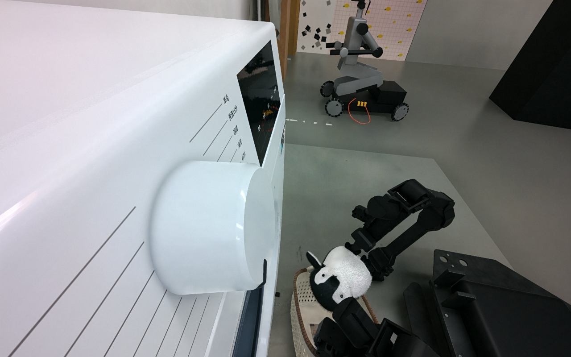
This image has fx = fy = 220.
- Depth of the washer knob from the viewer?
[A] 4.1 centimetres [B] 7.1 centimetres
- [B]
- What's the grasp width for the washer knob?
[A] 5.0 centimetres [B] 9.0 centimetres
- [A]
